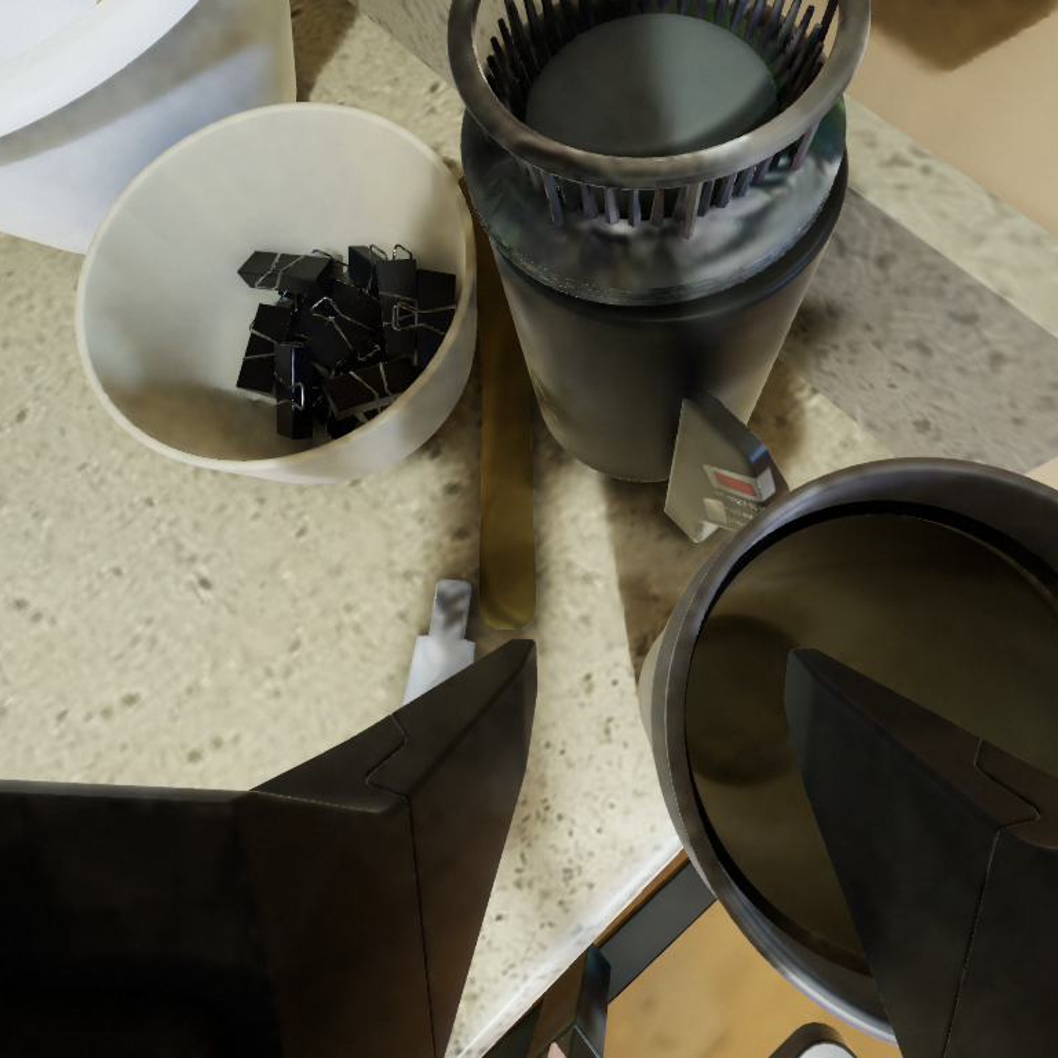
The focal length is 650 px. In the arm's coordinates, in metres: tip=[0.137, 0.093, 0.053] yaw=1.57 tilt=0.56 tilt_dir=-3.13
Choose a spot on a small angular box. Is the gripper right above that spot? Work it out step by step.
Small angular box: at (718, 471)
Spot straight below the gripper: (646, 679)
Offset right in the picture ~ 0.022 m
Offset up in the picture ~ 0.064 m
Picture right, in the arm's axes = (cos(yaw), sin(yaw)) = (cos(1.57), sin(1.57)) = (0.001, 1.000)
Picture up, in the arm's axes = (-sin(yaw), cos(yaw)) = (-1.000, 0.001)
Move = offset right * picture right + offset up * picture up = 0.022 * (0.001, 1.000) + 0.064 * (-1.000, 0.001) = (-0.064, 0.022) m
Target = tip + move = (0.137, 0.093) + (-0.064, 0.022) = (0.073, 0.115) m
Length of the move = sqrt((-0.064)**2 + 0.022**2) = 0.068 m
Lined up (within 0.02 m)? 0.068 >= 0.02, so no
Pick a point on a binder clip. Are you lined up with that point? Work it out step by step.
Binder clip: at (342, 329)
Spot straight below the gripper: (646, 679)
Offset right in the picture ~ -0.139 m
Offset up in the picture ~ 0.155 m
Picture right, in the arm's axes = (cos(yaw), sin(yaw)) = (cos(1.57), sin(1.57)) = (0.001, 1.000)
Picture up, in the arm's axes = (-sin(yaw), cos(yaw)) = (-1.000, 0.001)
Move = offset right * picture right + offset up * picture up = -0.139 * (0.001, 1.000) + 0.155 * (-1.000, 0.001) = (-0.155, -0.139) m
Target = tip + move = (0.137, 0.093) + (-0.155, -0.139) = (-0.018, -0.046) m
Length of the move = sqrt((-0.155)**2 + (-0.139)**2) = 0.208 m
Lined up (within 0.02 m)? 0.208 >= 0.02, so no
